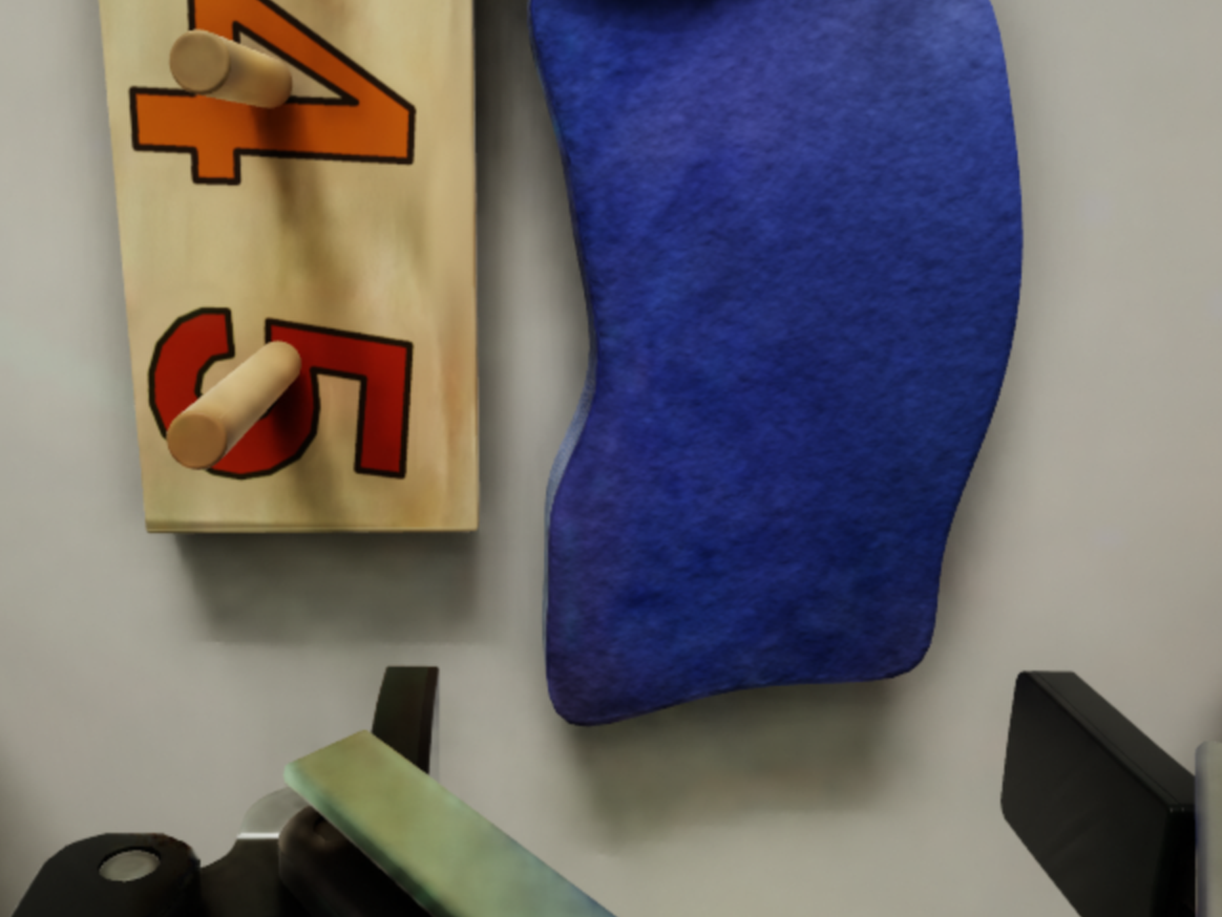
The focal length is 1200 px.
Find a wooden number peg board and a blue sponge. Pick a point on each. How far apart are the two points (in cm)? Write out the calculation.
Wooden number peg board: pixel (314, 260), depth ≈ 17.9 cm
Blue sponge: pixel (867, 256), depth ≈ 17.4 cm
Gap in the image plane ≈ 8.1 cm
Depth gap = 17.9 - 17.4 = 0.5 cm
Distance = sqrt(gap in the image plane^2 + depth gap^2) = sqrt(8.1^2 + 0.5^2) = 8.1 cm
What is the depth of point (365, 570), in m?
0.206
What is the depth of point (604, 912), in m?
0.086
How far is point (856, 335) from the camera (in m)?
0.177
